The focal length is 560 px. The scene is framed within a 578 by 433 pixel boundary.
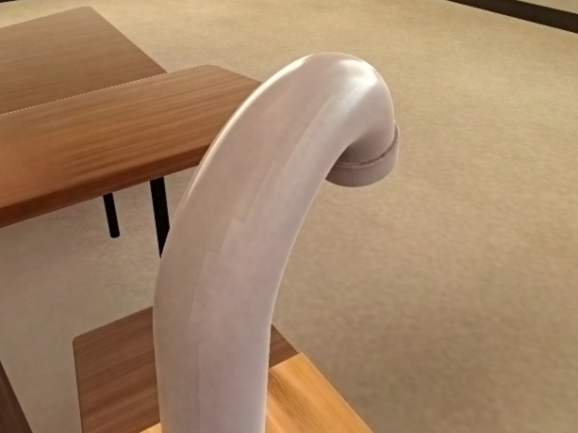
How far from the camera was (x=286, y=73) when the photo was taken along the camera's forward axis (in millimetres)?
100

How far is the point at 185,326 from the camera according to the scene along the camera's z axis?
0.278 ft

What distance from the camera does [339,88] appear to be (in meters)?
0.10

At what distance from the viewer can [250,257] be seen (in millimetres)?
84

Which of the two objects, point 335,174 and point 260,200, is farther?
point 335,174

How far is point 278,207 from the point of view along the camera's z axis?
0.282 feet

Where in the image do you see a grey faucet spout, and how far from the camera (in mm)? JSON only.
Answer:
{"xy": [270, 184], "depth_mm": 85}

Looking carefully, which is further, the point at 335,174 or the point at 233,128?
the point at 335,174

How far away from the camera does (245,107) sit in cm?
9.4

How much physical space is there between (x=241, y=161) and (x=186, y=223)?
0.042 ft

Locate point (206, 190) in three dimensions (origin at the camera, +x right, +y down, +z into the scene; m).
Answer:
(-0.013, -0.004, 0.085)

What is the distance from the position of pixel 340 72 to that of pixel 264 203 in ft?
0.11

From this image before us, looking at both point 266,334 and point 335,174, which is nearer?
point 266,334

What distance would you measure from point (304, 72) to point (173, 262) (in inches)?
1.63

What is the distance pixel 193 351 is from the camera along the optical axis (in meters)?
0.09

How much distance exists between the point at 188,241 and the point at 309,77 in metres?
0.04

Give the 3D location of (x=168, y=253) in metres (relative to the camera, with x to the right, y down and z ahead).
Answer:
(-0.019, 0.006, 0.087)

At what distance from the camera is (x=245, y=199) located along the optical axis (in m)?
0.08
